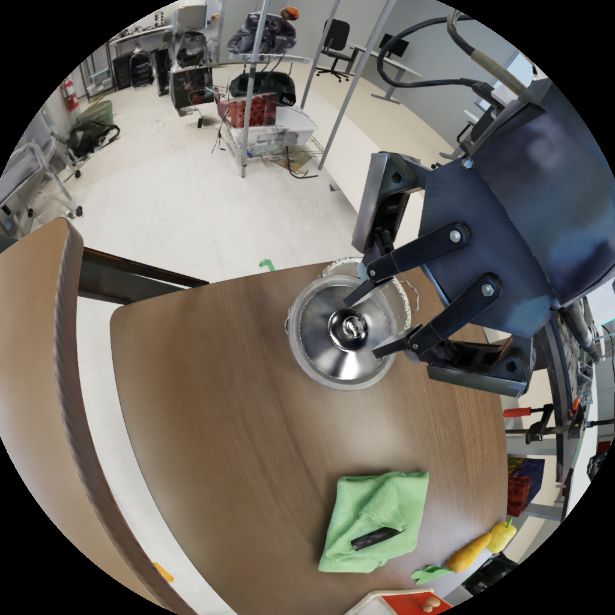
larger camera distance pixel x=324, y=242 or pixel x=240, y=551 = pixel x=324, y=242
d(pixel x=348, y=298, the green towel seen at x=363, y=521) (mm) = 197
camera depth of the green towel seen at x=363, y=521 (mm) = 135
sensor-to-pixel x=355, y=186 distance (mm) = 1363
pixel x=406, y=276 observed depth (mm) = 261
